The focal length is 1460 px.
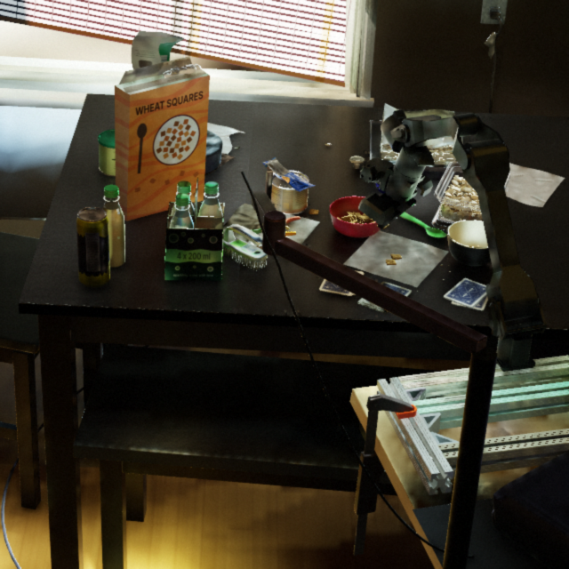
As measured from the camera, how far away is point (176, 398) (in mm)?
3012

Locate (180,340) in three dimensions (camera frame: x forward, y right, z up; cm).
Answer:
(280.6, -20.1, -10.7)

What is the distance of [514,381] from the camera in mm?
2589

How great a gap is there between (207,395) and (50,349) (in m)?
0.378

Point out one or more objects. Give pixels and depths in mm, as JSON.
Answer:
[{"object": "bottle carrier", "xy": [201, 254], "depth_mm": 2803}, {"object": "white napkin", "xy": [386, 244], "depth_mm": 2981}, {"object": "can", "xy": [90, 258], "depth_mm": 2754}]

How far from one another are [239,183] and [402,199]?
1.499 feet

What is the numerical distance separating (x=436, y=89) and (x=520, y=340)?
168.9 centimetres

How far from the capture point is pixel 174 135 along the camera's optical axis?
9.756 ft

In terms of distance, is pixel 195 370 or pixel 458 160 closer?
pixel 458 160

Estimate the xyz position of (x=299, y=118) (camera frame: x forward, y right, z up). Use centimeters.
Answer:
(348.1, 3.5, 39.6)

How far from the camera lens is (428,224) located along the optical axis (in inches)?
120.76

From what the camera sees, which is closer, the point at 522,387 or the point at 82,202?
the point at 522,387

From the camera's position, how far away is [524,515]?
7.168 feet

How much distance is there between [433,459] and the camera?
2368mm

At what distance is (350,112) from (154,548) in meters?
1.134

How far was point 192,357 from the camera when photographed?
314.1 centimetres

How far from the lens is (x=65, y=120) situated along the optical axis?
4.128 metres

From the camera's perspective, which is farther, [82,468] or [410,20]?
[410,20]
